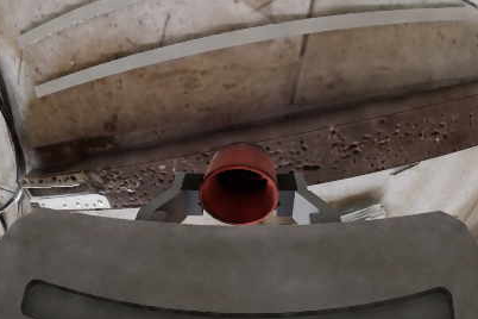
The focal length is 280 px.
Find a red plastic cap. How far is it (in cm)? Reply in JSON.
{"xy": [236, 185], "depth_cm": 16.3}
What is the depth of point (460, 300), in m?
0.06
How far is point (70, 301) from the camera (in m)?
0.07
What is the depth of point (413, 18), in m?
0.20
